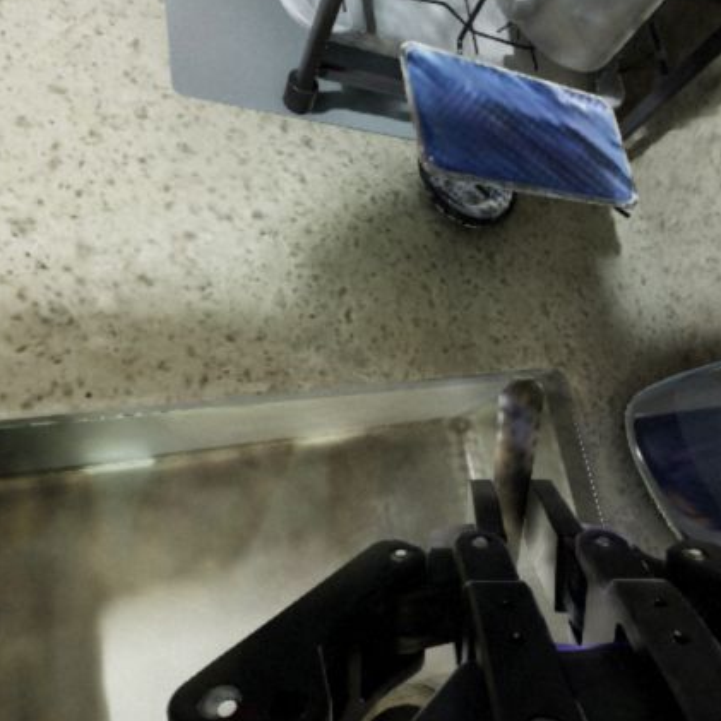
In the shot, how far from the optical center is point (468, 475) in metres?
0.482

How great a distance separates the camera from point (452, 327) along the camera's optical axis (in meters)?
0.339

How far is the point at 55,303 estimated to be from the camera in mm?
272

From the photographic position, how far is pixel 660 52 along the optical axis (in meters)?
0.370

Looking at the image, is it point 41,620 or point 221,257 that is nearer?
point 221,257

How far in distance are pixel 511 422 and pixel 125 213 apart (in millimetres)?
234

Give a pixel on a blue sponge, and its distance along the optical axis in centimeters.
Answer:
(560, 146), 30.8 centimeters

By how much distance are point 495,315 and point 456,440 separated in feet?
0.564

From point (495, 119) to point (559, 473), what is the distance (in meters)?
0.238

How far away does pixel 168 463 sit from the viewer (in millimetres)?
409

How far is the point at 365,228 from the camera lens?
34.2 centimetres

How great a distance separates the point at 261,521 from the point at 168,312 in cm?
19.5

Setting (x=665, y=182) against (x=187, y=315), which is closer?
(x=187, y=315)

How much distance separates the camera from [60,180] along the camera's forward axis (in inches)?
11.50

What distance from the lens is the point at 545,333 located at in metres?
0.362

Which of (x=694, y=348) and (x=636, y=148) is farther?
(x=636, y=148)

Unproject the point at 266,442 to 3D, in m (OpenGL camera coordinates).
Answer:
(-0.069, -0.066, -0.431)

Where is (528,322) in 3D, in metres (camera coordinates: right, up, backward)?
(0.115, 0.024, -0.360)
